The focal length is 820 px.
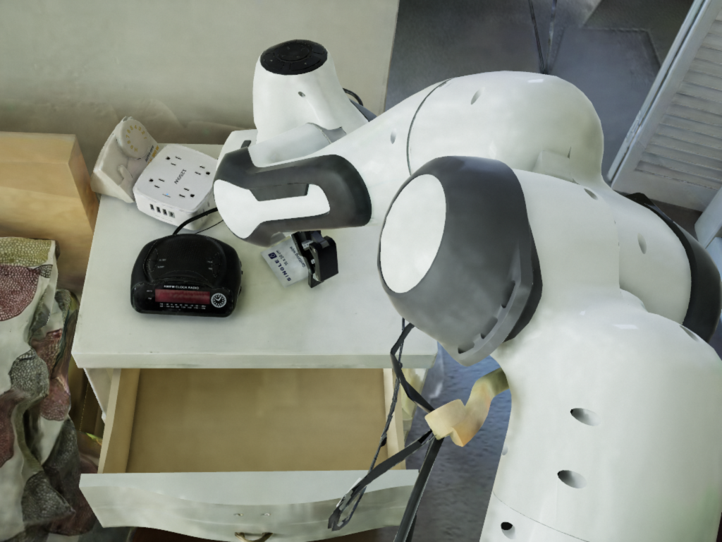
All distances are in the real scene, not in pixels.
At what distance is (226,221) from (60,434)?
0.62m

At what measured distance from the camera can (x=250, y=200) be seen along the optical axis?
0.75 m

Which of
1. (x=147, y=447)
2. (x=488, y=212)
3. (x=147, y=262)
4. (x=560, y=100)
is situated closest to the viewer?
(x=488, y=212)

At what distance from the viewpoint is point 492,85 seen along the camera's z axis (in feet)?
1.74

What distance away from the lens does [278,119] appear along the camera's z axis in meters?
0.84

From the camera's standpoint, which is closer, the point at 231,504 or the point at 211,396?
the point at 231,504

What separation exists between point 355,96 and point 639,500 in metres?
0.78

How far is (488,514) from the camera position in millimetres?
420

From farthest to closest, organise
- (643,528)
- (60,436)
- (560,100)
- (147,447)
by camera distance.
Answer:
(60,436)
(147,447)
(560,100)
(643,528)

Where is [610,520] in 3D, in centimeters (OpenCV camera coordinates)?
(11.2, 11.2, 36.6)

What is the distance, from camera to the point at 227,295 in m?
1.03

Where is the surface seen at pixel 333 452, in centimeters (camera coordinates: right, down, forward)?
(-3.8, 25.4, 115.0)

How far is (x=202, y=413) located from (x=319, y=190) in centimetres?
61.4

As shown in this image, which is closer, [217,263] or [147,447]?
[217,263]

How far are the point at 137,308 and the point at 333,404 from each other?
32.5 cm

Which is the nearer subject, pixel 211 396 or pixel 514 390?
pixel 514 390

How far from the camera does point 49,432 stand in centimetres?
120.2

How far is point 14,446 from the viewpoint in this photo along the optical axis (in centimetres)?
116.1

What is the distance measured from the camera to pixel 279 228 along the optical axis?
737 mm

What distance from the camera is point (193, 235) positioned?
106.9 centimetres

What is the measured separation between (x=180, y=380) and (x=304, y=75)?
568 mm

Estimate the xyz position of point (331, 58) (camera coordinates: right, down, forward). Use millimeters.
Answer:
(-30, -214, 826)

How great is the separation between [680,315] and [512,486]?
156 millimetres
